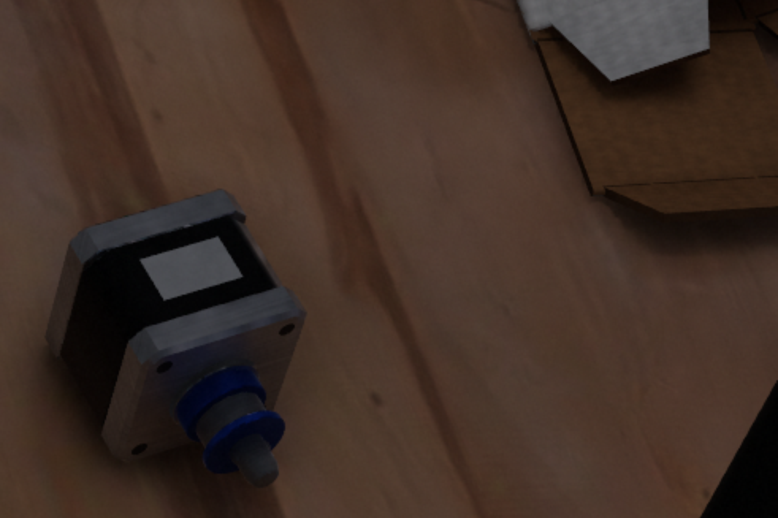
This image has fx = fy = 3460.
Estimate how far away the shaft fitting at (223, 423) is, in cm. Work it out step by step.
Actual size: about 1.9 cm
Edges: (195, 441), (265, 398)
Size in the image = sqrt((265 - 195)^2 + (441 - 398)^2) = 82 px
Distance from the camera = focal length * actual size / size in the image = 3460 * 1.9 / 82 = 80.2 cm
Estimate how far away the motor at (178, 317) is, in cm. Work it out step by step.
Actual size: about 5.4 cm
Edges: (65, 363), (278, 278)
Size in the image = sqrt((278 - 65)^2 + (363 - 278)^2) = 229 px
Distance from the camera = focal length * actual size / size in the image = 3460 * 5.4 / 229 = 81.6 cm
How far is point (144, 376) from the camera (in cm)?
75.2
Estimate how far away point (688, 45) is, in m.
0.874
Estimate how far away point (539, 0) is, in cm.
88.9
